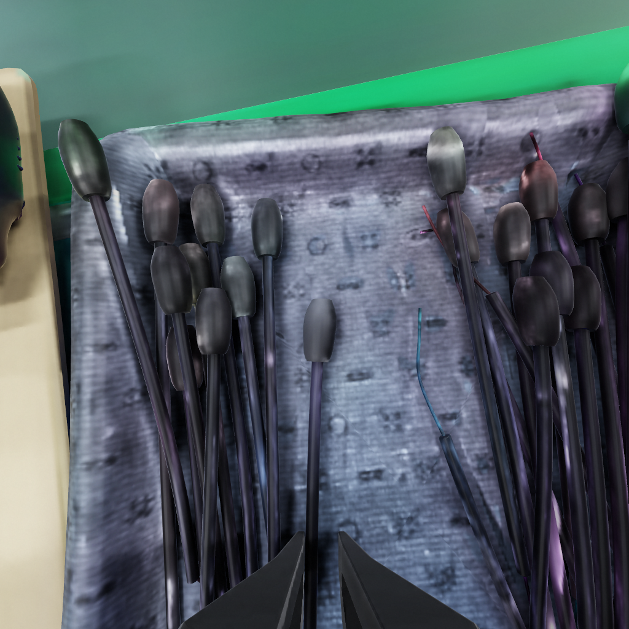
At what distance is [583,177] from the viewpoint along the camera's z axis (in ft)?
0.493

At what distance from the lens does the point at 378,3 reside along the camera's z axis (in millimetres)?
205

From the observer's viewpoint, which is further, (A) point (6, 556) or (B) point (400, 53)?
(B) point (400, 53)

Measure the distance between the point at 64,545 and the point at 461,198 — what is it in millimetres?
234

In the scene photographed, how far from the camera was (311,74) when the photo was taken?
197mm

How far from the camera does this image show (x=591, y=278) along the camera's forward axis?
126mm

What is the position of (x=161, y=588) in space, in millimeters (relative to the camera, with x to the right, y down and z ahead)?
(-60, 108, 122)

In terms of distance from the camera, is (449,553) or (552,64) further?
(552,64)

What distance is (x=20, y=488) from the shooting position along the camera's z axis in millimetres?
134

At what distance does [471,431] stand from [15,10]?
14.80 inches

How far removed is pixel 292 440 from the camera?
0.135 m

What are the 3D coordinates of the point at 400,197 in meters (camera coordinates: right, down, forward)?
(0.042, -0.057, 0.151)

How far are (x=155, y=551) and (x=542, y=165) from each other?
0.230 meters

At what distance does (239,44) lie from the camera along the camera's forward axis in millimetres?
201

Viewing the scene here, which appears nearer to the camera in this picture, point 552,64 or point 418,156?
point 418,156

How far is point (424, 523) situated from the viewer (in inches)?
5.09

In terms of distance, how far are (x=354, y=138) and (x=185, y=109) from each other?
0.127 meters

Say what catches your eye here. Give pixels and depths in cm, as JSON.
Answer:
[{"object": "dark thin stick", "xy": [539, 317], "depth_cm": 11.6}, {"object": "dark rod", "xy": [319, 347], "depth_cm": 12.8}]
